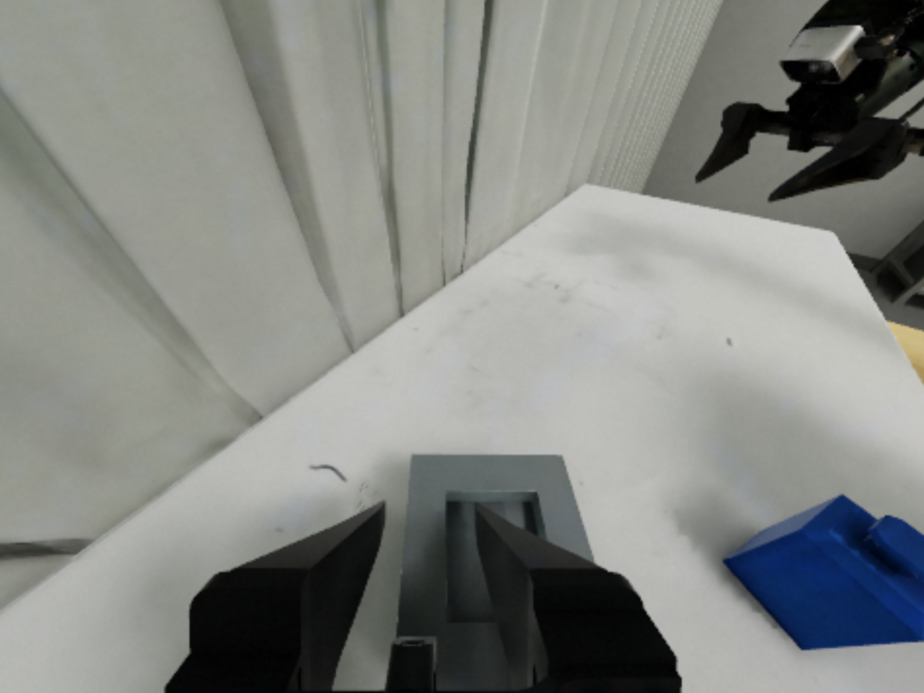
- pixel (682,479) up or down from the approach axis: Down.
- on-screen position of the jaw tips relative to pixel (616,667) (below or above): Above.
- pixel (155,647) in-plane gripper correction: Left: 158 mm, then down: 92 mm.
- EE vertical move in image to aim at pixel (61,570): Down.
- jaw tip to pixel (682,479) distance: 227 mm.
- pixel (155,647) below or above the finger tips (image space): Below.
